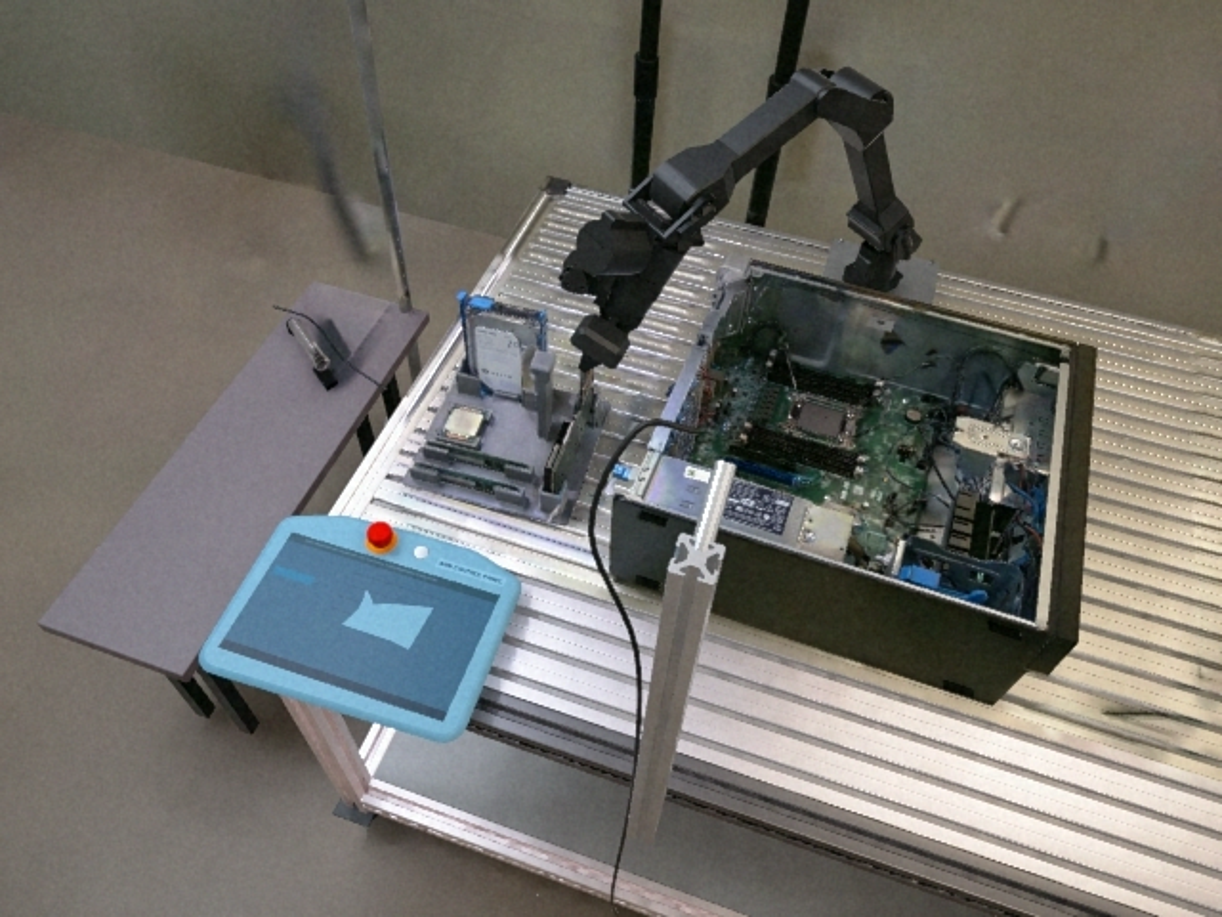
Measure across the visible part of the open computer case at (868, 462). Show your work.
True size ≈ 44.5 cm
Endpoints: (820, 649), (911, 300)
Apparent size = sqrt((911 - 820)^2 + (649 - 300)^2) = 361 px
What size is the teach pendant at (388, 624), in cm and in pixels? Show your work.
True size ≈ 29.9 cm
Endpoints: (243, 580), (494, 657)
Apparent size = sqrt((494 - 243)^2 + (657 - 580)^2) = 263 px
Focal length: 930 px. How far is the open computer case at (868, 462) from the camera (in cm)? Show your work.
Depth = focal length * true size / apparent size = 930 * 44.5 / 361 = 114.6 cm
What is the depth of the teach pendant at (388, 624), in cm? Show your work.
Depth = focal length * true size / apparent size = 930 * 29.9 / 263 = 105.7 cm
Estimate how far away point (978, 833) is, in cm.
93.6
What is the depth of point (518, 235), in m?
1.48
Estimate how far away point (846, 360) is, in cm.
126.2
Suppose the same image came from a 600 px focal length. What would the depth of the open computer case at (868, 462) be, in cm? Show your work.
Depth = focal length * true size / apparent size = 600 * 44.5 / 361 = 74.0 cm
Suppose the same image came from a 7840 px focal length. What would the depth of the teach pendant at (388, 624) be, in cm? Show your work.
Depth = focal length * true size / apparent size = 7840 * 29.9 / 263 = 891.3 cm
